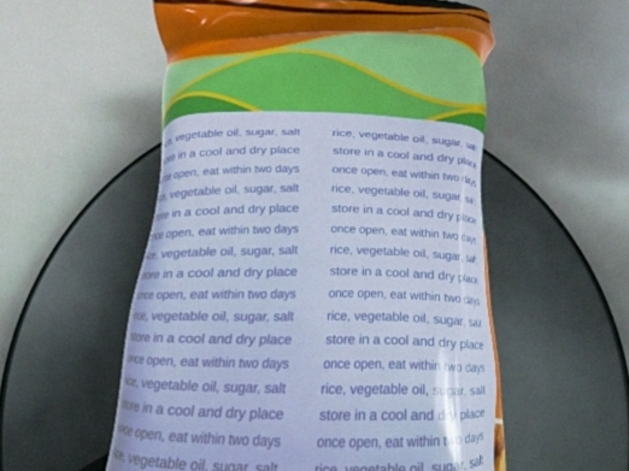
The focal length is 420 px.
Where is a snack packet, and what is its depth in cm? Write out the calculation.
Pixel: (364, 294)
Opposite edges: (143, 262), (486, 262)
Size in the image = 486 − 143 = 343 px
Physical size ≈ 7.7 cm
Distance from the camera = focal length × physical size ÷ size in the image = 420 × 7.7 ÷ 343 = 9.4 cm
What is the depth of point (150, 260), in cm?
9.4
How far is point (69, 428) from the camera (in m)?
0.15
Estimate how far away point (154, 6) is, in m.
0.13
